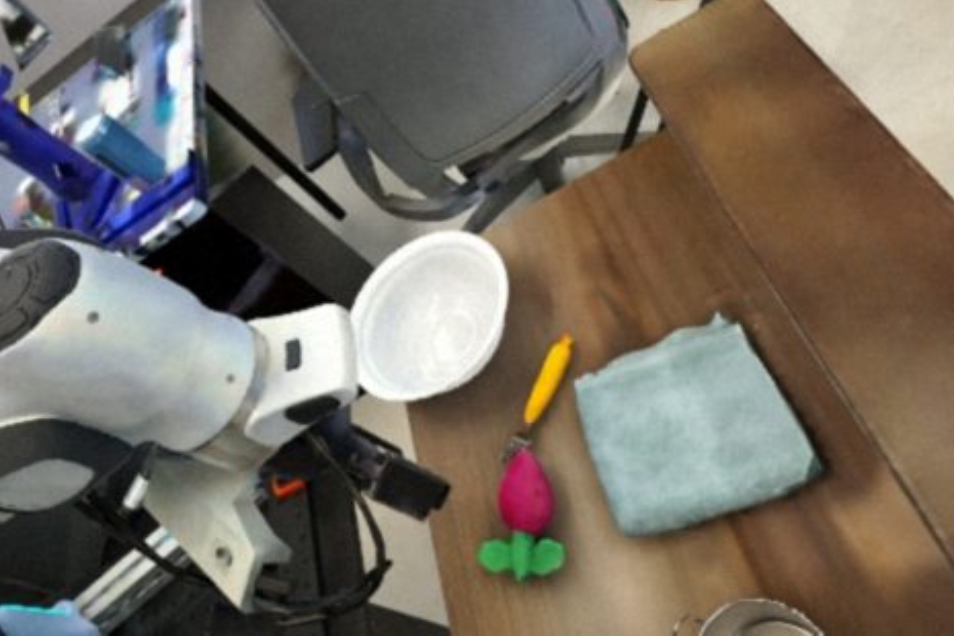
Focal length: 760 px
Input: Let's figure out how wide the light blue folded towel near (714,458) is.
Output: About 6.9in
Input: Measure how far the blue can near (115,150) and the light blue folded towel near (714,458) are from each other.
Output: About 40.7in
